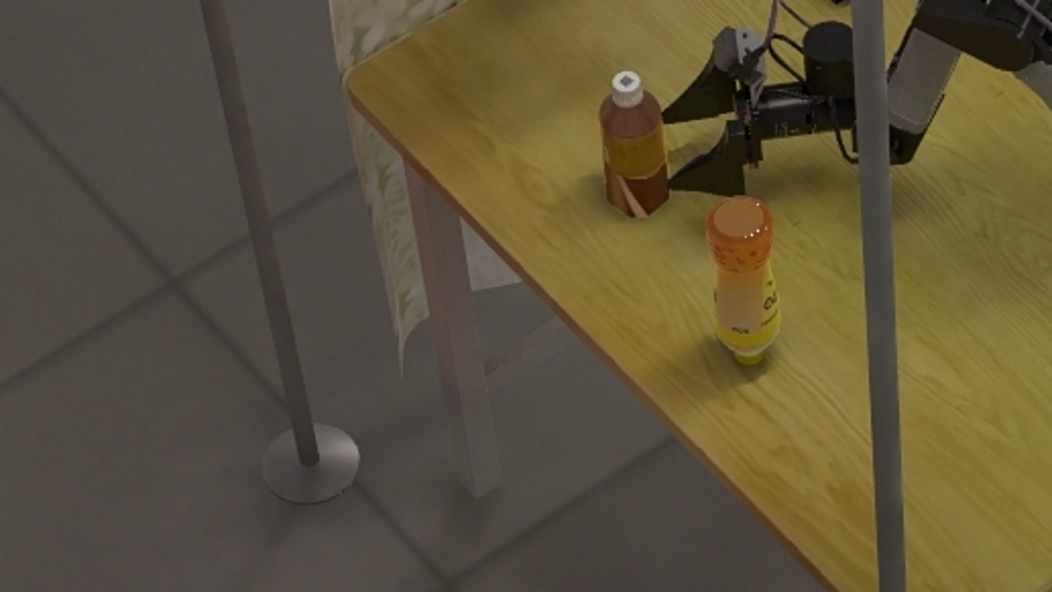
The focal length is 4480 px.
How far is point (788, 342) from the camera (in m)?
4.614
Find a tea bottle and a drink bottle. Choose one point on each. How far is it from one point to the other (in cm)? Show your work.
Tea bottle: at (633, 131), depth ≈ 461.8 cm
Drink bottle: at (745, 245), depth ≈ 441.9 cm
Offset in the image plane ≈ 16.6 cm
Depth offset = 461.8 - 441.9 = 19.9 cm
Distance = sqrt(offset in the image plane^2 + depth offset^2) = sqrt(16.6^2 + 19.9^2) = 25.9 cm
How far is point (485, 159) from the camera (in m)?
4.787
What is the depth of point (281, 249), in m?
5.678
